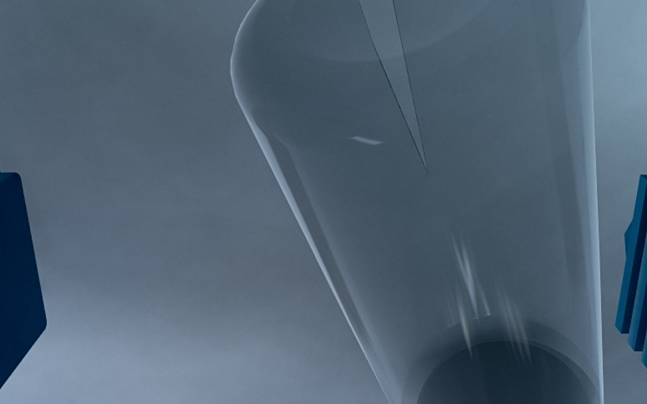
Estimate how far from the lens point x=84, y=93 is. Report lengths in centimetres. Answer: Point x=84, y=93 sits about 15.6 cm away.
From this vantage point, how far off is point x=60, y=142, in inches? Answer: About 6.5 in.
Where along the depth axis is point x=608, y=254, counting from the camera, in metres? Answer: Looks like 0.232 m.
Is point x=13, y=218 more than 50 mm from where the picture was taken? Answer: yes
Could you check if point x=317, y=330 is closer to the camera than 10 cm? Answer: no
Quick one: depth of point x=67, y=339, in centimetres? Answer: It's about 21.6 cm away.
